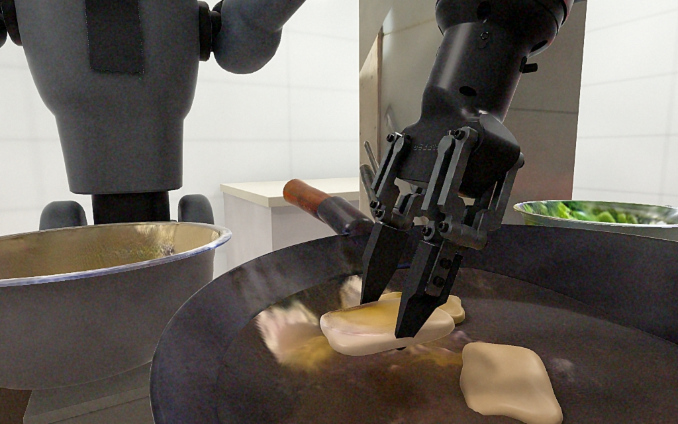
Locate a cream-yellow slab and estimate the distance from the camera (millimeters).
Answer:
(366,320), 235 millimeters

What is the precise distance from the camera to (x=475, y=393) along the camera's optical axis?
0.223 m

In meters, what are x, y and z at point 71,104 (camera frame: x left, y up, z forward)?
(0.397, 0.160, 0.608)

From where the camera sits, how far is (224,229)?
49.3cm

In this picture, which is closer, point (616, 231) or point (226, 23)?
point (616, 231)

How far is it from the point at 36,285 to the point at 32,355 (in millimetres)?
62

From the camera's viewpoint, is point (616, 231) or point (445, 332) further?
point (616, 231)

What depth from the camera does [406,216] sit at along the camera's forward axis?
26.9 cm

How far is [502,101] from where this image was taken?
22.1cm

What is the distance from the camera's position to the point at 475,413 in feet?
0.689

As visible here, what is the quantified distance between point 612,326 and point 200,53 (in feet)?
2.417

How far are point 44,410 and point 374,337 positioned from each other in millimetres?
299

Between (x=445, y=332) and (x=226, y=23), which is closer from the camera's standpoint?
(x=445, y=332)

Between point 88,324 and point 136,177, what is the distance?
0.384 metres

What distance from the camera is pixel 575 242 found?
0.386 m

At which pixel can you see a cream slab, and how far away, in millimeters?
[522,389], 224 millimeters

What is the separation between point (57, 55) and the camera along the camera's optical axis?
591mm

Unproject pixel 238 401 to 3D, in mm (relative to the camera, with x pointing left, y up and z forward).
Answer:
(51, -96, 208)

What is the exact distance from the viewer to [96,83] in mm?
607
